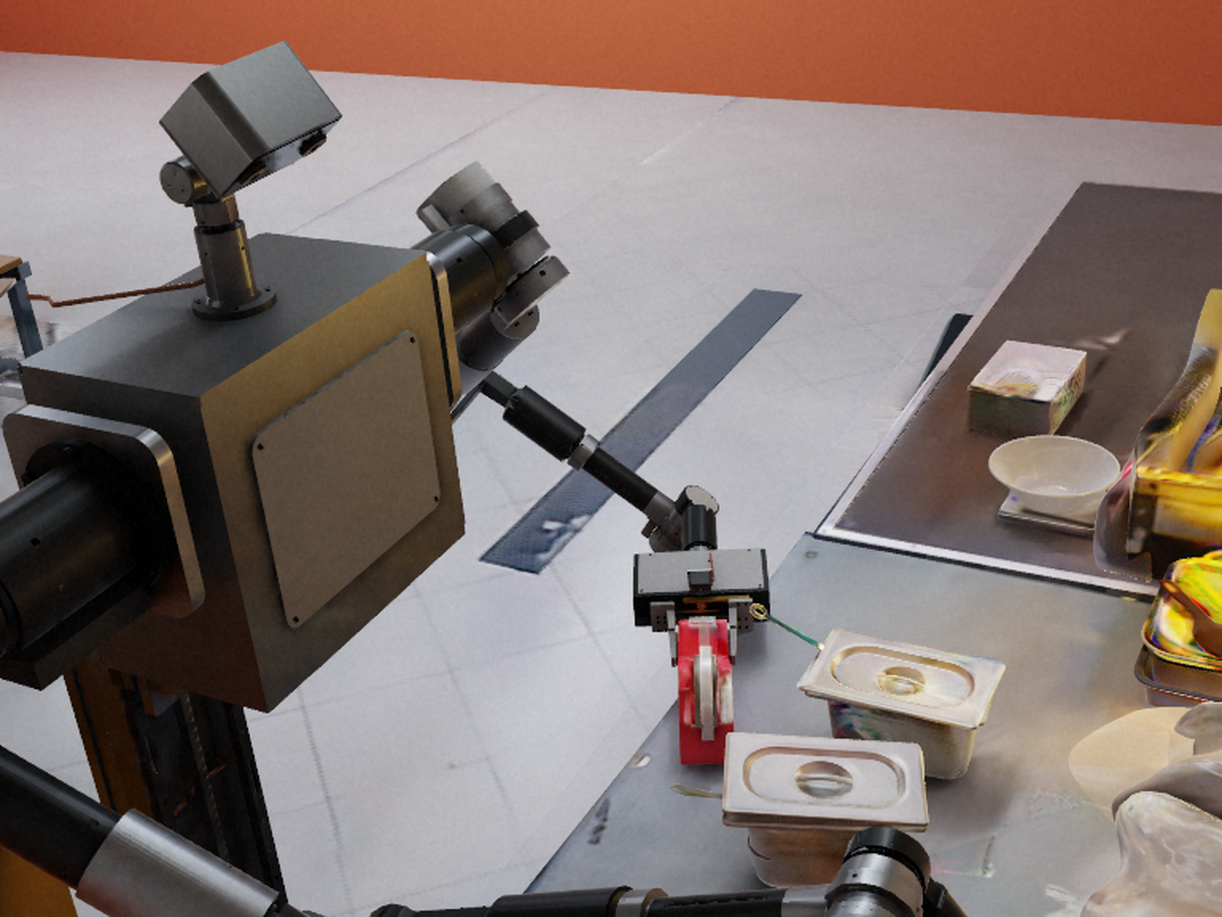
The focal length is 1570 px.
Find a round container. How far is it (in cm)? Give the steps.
Pixel: (1035, 476)
Edges: (992, 475), (1118, 475)
Size in the image = 1118 - 992 = 126 px
Real size ≈ 15.3 cm
Depth = focal length · real size / size in the image = 1570 · 15.3 / 126 = 190.6 cm
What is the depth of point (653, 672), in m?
3.120
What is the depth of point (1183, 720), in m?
1.384
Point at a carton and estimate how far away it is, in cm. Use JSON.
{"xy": [1003, 401], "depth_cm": 216.3}
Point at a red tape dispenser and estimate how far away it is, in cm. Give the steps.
Pixel: (707, 661)
Edges: (677, 690), (731, 690)
Size in the image = 731 - 677 = 54 px
Real size ≈ 5.5 cm
Depth = focal length · real size / size in the image = 1570 · 5.5 / 54 = 159.9 cm
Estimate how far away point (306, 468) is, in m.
1.236
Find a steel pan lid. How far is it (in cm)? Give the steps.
Pixel: (842, 793)
Edges: (724, 773), (924, 785)
Size in the image = √((924 - 724)² + (785 - 773)²) = 200 px
Real size ≈ 17.9 cm
Depth = focal length · real size / size in the image = 1570 · 17.9 / 200 = 140.5 cm
